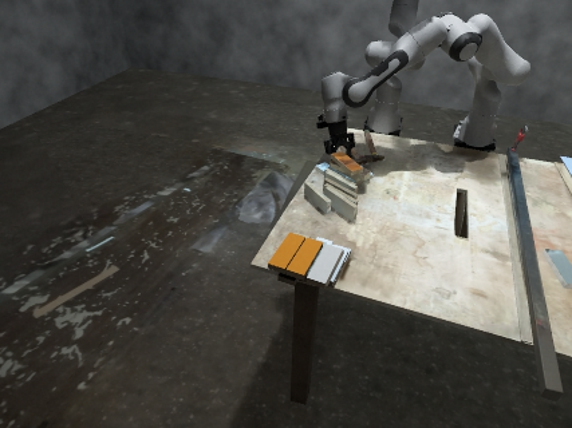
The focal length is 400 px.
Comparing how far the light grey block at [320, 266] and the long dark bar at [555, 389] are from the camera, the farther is the light grey block.
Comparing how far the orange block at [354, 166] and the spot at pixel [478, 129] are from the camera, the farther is the spot at pixel [478, 129].
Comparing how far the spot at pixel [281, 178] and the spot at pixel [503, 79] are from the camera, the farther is the spot at pixel [281, 178].
